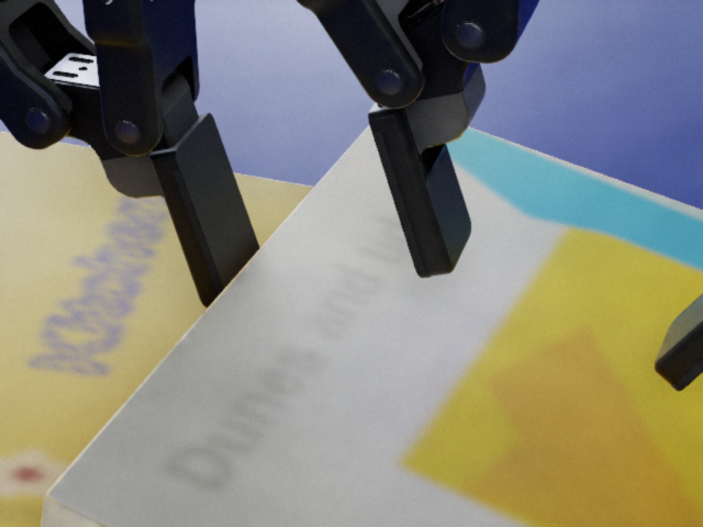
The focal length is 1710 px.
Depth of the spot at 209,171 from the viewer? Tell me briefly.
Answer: About 14.2 inches from the camera.
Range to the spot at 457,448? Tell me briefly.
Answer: Approximately 12.7 inches.
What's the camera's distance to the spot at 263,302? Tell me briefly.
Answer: About 14.0 inches from the camera.
